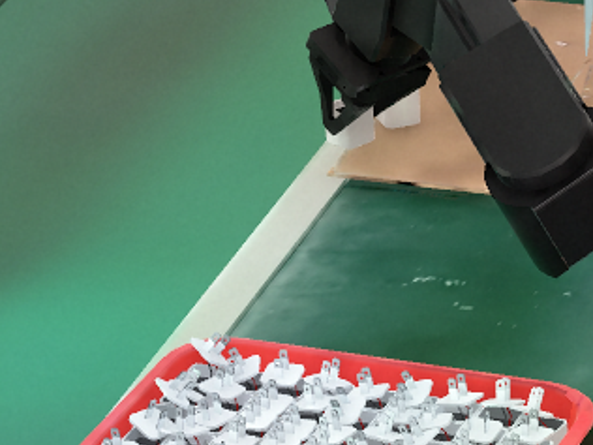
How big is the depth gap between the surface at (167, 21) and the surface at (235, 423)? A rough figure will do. By about 0.8 m.
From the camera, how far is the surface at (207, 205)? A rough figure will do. The surface at (207, 205) sits about 4.0 m away.
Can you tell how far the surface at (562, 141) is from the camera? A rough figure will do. I'd say 3.6 m.
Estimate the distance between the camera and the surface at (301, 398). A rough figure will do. Approximately 3.6 m.
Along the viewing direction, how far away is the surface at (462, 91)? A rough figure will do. Its depth is about 3.6 m.
